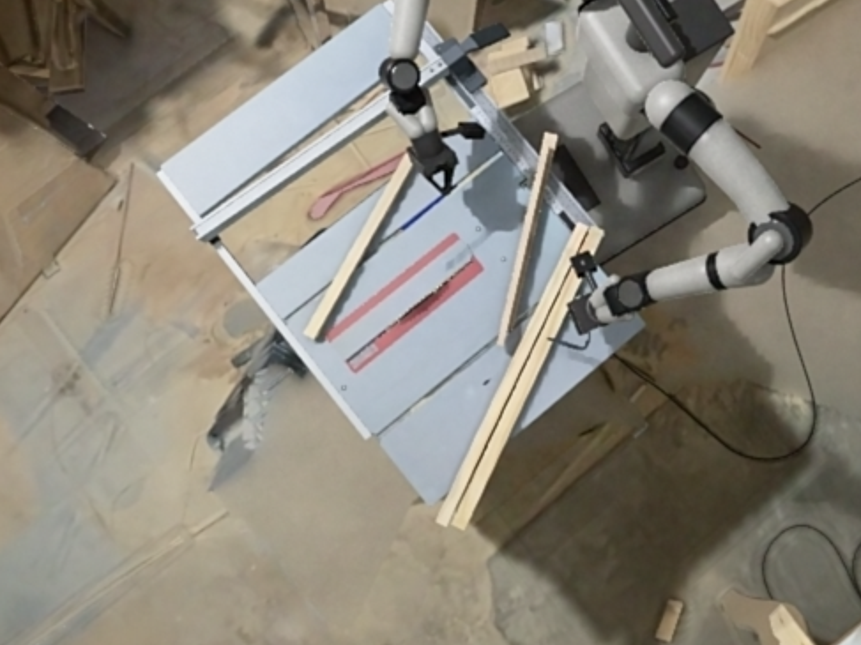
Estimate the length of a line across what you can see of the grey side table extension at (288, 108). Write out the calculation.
True size ≈ 13.8 cm
Endpoints: (270, 84), (310, 137)
Size in the image = √((310 - 270)² + (137 - 84)²) = 66 px
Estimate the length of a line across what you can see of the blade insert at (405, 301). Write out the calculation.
True size ≈ 33.7 cm
Endpoints: (339, 355), (471, 249)
Size in the image = √((471 - 339)² + (355 - 249)²) = 169 px
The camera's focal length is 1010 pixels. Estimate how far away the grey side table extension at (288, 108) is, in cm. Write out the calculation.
Distance = focal length · true size / size in the image = 1010 · 13.8 / 66 = 211.2 cm
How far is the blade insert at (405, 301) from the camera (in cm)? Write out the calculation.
Distance = focal length · true size / size in the image = 1010 · 33.7 / 169 = 201.4 cm
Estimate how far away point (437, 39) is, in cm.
214.7
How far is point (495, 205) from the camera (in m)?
2.08
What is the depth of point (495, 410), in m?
1.99
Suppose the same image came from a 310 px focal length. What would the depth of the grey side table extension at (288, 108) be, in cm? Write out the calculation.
Distance = focal length · true size / size in the image = 310 · 13.8 / 66 = 64.8 cm
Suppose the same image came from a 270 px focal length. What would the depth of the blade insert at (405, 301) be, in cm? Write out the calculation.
Distance = focal length · true size / size in the image = 270 · 33.7 / 169 = 53.8 cm
